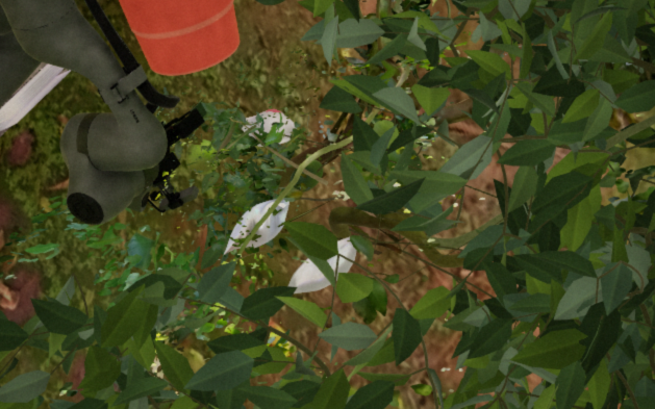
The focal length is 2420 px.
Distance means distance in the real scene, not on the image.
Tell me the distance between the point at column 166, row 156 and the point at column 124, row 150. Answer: 0.7 ft
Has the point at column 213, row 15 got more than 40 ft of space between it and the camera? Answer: No
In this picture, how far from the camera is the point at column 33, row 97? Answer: 15.0 ft
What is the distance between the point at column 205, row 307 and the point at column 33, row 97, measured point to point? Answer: 2.0 ft
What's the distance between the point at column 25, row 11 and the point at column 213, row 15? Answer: 4.6 ft
